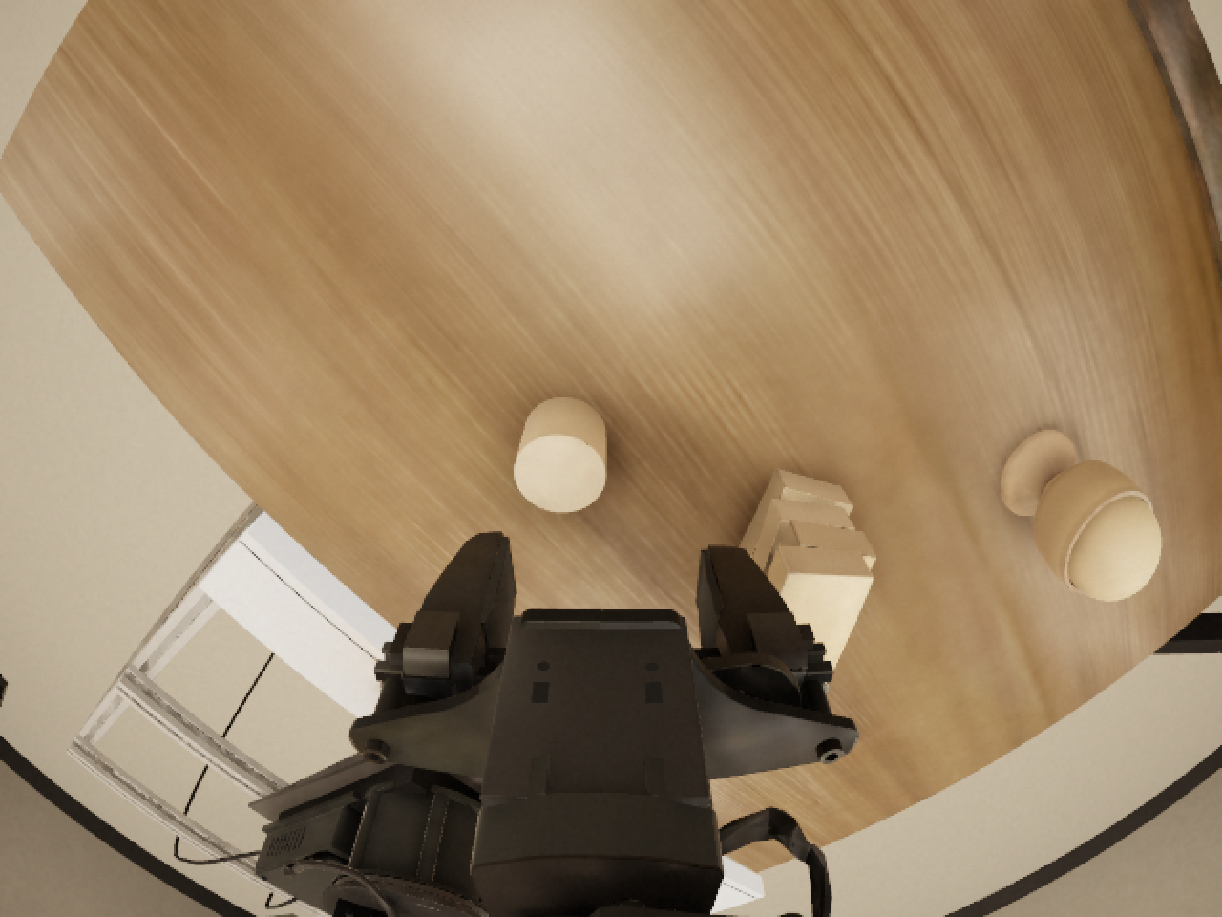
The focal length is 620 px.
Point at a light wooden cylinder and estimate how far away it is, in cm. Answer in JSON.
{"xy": [573, 426], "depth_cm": 19.5}
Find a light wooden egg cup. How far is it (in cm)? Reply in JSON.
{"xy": [1047, 491], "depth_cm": 19.7}
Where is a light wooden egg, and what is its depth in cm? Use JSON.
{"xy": [1117, 562], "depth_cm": 16.3}
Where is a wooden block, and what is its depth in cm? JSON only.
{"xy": [783, 490], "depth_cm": 21.7}
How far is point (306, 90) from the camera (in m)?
0.164
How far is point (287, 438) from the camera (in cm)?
22.3
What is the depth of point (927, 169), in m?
0.176
